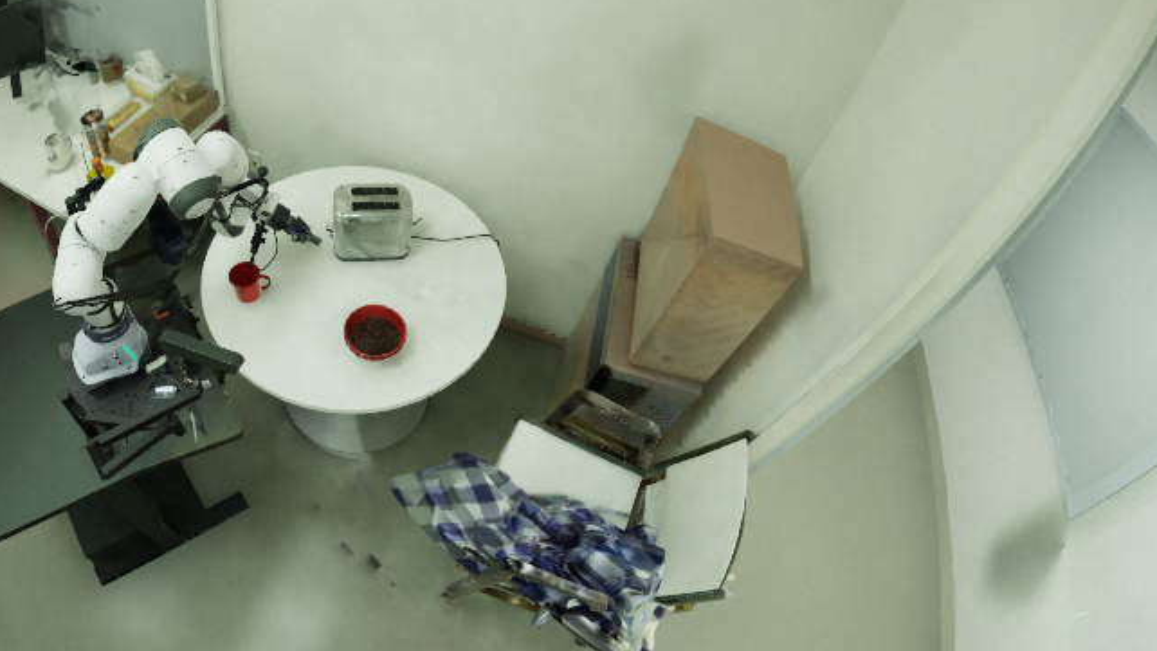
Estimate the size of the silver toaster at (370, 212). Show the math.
Actual size: about 22.8 cm
Endpoints: (370, 183), (370, 261)
Size in the image = 261 - 183 = 78 px
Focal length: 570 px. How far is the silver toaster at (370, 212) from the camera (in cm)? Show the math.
Distance = focal length * actual size / size in the image = 570 * 22.8 / 78 = 166.6 cm
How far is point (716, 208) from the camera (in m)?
1.246
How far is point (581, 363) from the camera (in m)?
1.881
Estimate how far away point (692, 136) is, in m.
1.524
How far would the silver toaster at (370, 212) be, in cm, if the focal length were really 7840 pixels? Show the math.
Distance = focal length * actual size / size in the image = 7840 * 22.8 / 78 = 2291.7 cm
